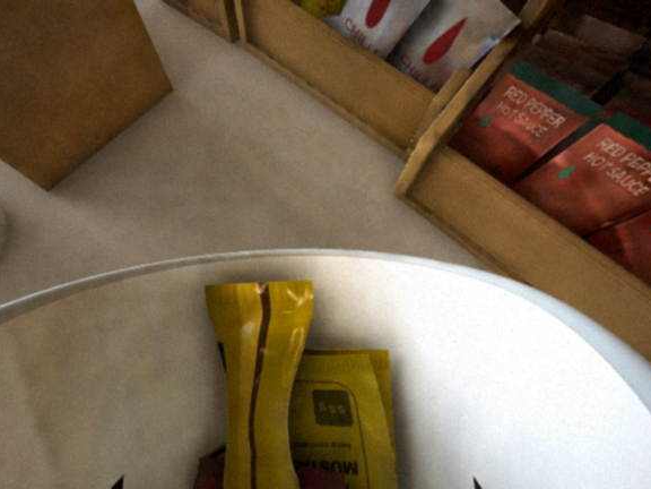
measured depth of pixel <258, 45>: 9 inches
pixel <397, 26> distance from lens: 6 inches
the hot sauce sachet at <500, 135> camera range: 6 inches
pixel <615, 23> observed depth: 6 inches
pixel <237, 386> depth from viewpoint: 3 inches
distance camera to pixel <615, 299>: 5 inches
which nearer pixel <293, 408> vs pixel <423, 113>: pixel <293, 408>
